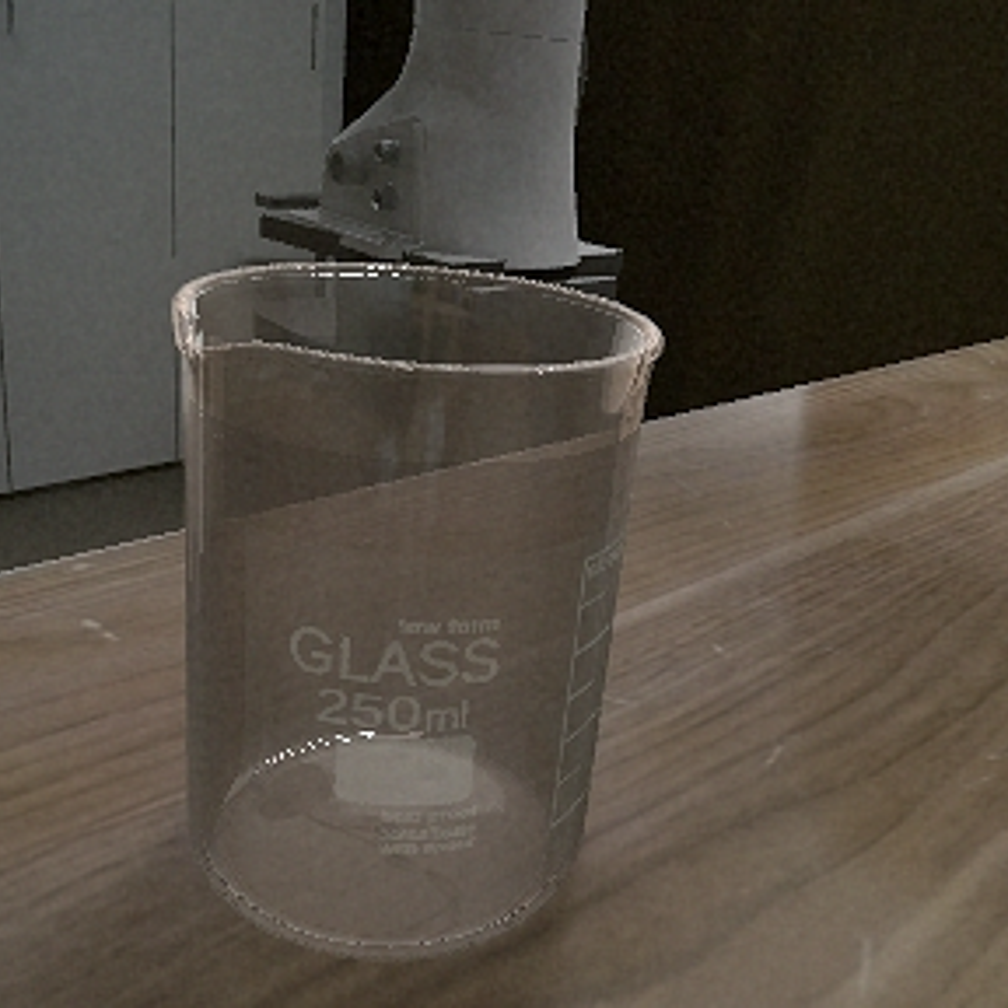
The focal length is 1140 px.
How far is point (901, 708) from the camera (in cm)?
26.4
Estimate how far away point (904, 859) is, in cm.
21.1
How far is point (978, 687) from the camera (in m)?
0.28
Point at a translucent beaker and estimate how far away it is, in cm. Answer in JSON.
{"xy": [358, 810], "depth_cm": 16.1}
